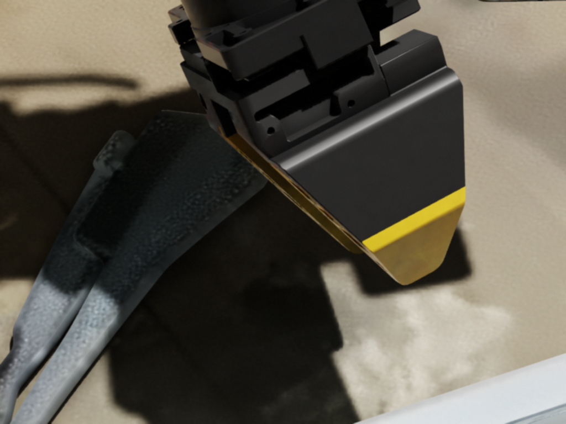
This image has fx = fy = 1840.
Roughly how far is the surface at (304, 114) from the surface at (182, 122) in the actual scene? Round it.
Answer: 19 cm
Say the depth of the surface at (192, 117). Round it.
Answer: 73 cm
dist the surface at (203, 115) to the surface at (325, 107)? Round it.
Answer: 19 cm
